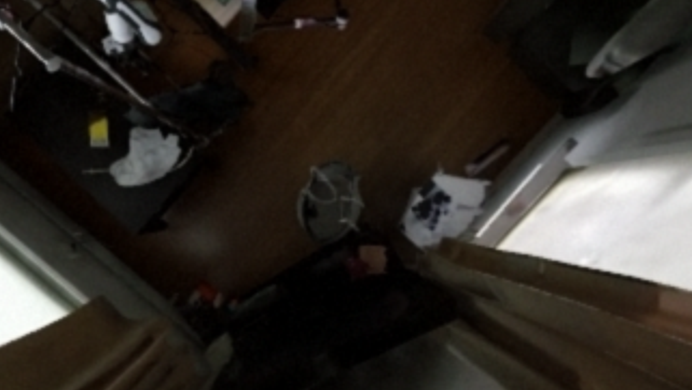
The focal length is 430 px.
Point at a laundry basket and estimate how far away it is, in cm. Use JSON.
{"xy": [328, 223], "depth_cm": 259.0}
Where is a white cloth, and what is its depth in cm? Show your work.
Pixel: (145, 160)
Edges: (130, 185), (161, 133)
Apparent span = √((161 - 130)² + (185 - 133)²) = 61 px
True span ≈ 29.8 cm
Distance from the camera = focal length × true span / apparent span = 430 × 29.8 / 61 = 210.1 cm
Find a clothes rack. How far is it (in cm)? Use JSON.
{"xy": [54, 63], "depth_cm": 96.1}
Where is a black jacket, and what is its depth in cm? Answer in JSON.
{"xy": [199, 106], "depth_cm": 209.6}
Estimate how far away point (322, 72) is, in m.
2.486
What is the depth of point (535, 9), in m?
1.946
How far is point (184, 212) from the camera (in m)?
2.642
